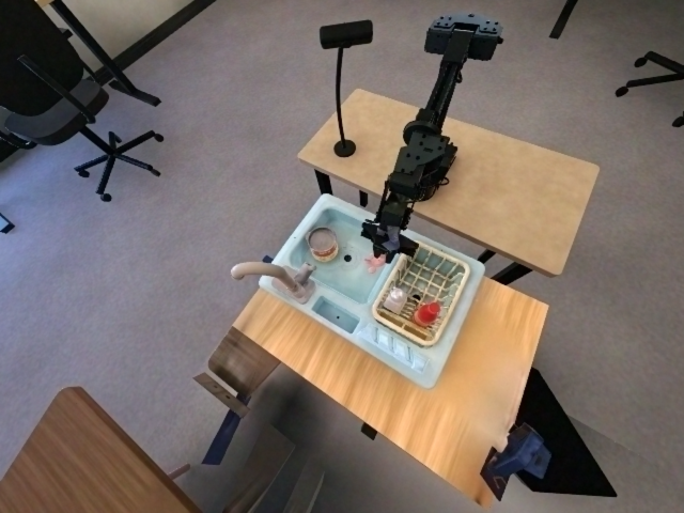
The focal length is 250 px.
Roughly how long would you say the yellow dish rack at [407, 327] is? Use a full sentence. The longest visible dimension of the yellow dish rack at [407, 327] is 19 cm.
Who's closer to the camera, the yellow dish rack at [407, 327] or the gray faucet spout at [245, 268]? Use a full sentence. Between the gray faucet spout at [245, 268] and the yellow dish rack at [407, 327], the nearer to the camera turns out to be the gray faucet spout.
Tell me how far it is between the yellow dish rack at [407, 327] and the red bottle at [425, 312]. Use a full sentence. Going straight from the yellow dish rack at [407, 327] to the red bottle at [425, 312] covers 9 cm.
